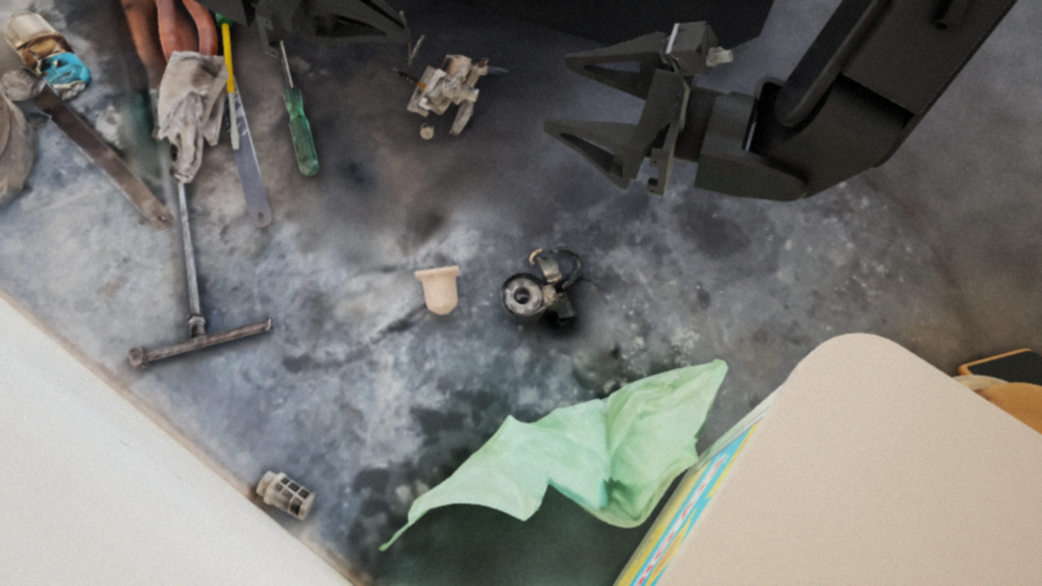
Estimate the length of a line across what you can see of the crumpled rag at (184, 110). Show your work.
Real span ~ 11.2 cm
Endpoints: (169, 157), (202, 55)
Span in pixels = sqrt((202 - 169)**2 + (157 - 55)**2) = 107 px
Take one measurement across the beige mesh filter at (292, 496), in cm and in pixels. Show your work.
Real span ~ 5.3 cm
Endpoints: (260, 480), (313, 507)
Span in pixels = sqrt((313 - 260)**2 + (507 - 480)**2) = 59 px
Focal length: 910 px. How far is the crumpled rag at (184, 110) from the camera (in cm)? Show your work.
Depth = focal length * real span / span in pixels = 910 * 11.2 / 107 = 95.3 cm
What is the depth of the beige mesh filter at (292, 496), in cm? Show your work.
Depth = focal length * real span / span in pixels = 910 * 5.3 / 59 = 81.7 cm
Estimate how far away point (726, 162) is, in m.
0.644
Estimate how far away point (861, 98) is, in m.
0.588
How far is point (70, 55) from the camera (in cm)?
94.7
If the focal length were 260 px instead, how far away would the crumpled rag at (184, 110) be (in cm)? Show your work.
Depth = focal length * real span / span in pixels = 260 * 11.2 / 107 = 27.2 cm
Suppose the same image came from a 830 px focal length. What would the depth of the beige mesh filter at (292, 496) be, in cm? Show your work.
Depth = focal length * real span / span in pixels = 830 * 5.3 / 59 = 74.6 cm
